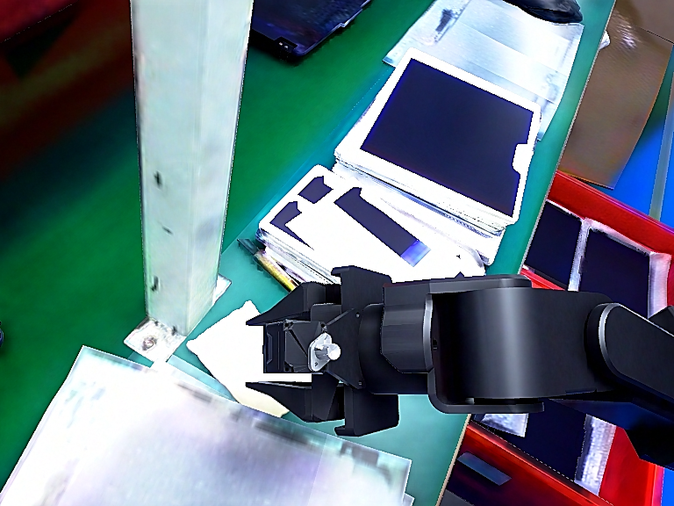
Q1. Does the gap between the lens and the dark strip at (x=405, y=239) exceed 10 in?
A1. Yep.

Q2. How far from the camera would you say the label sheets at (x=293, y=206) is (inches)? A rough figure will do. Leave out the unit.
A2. 24

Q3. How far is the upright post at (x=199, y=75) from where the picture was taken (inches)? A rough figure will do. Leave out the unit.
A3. 12

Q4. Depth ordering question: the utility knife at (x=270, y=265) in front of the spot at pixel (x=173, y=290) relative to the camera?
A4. Nope.

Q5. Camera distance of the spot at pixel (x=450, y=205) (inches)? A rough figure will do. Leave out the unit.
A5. 25

